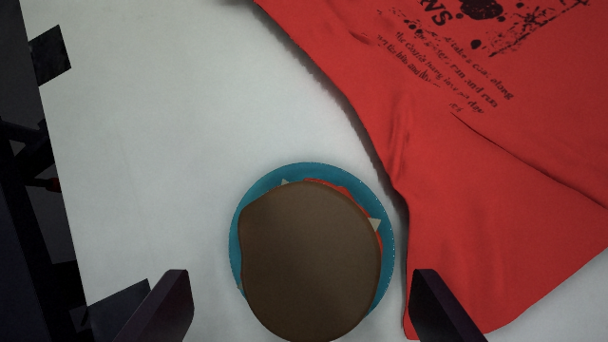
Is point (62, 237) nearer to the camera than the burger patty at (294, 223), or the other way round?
The burger patty at (294, 223).
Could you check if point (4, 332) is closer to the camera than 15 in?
Yes.
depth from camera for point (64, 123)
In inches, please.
7.9 in.
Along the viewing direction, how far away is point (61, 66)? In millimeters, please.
212 mm.
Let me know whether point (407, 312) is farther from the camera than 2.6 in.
Yes.
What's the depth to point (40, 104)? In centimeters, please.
121.6 cm.
